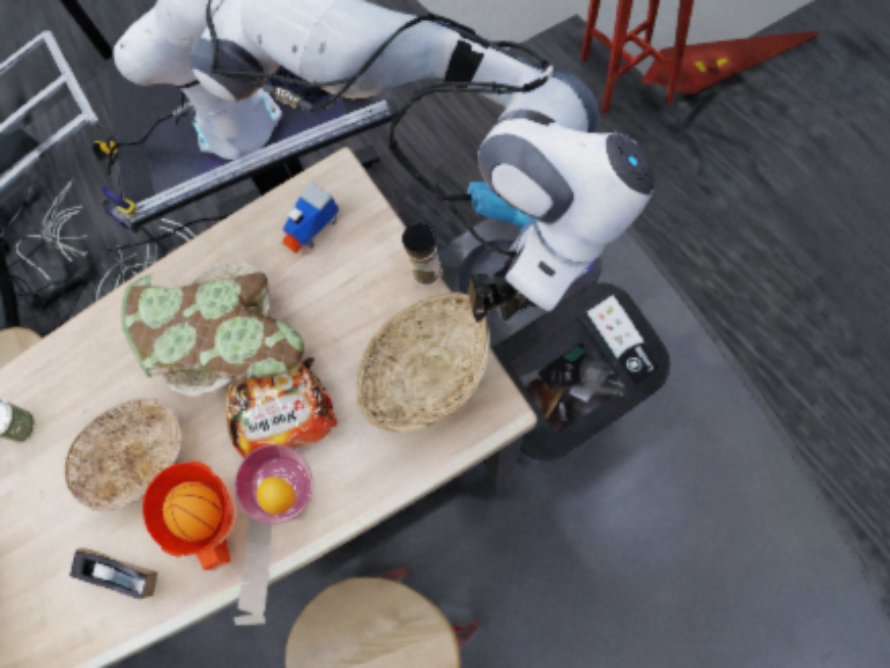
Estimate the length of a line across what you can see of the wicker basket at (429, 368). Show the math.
Physical size: about 17.1 cm
Edge pixels: (386, 321), (458, 408)
Apparent size = sqrt((458 - 386)^2 + (408 - 321)^2) = 113 px
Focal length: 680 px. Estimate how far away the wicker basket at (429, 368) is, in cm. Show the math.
Distance from the camera = focal length * physical size / apparent size = 680 * 17.1 / 113 = 102.9 cm
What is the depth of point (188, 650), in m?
1.910
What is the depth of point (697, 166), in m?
2.107
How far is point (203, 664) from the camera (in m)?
1.886
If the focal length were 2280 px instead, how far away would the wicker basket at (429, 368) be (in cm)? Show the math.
Distance from the camera = focal length * physical size / apparent size = 2280 * 17.1 / 113 = 345.0 cm
